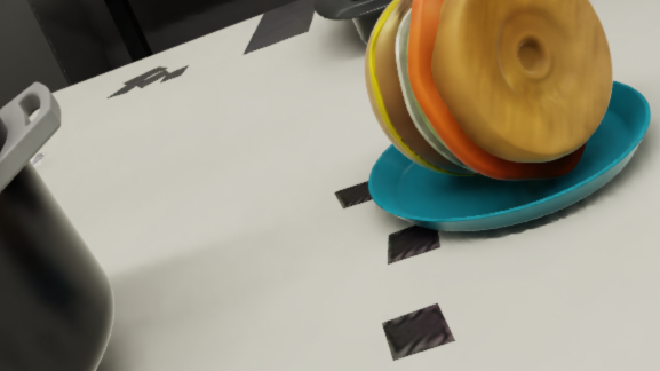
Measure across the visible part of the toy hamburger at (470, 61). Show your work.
True size: about 8.0 cm
Endpoints: (366, 52), (612, 74)
Size in the image = sqrt((612 - 366)^2 + (74 - 52)^2) = 247 px
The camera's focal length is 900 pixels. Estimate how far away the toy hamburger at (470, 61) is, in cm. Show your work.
Depth = focal length * true size / size in the image = 900 * 8.0 / 247 = 29.1 cm
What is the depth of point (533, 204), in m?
0.271
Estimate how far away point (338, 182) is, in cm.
36.6
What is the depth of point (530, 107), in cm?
27.7
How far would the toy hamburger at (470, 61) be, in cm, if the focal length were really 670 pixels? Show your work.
Depth = focal length * true size / size in the image = 670 * 8.0 / 247 = 21.7 cm
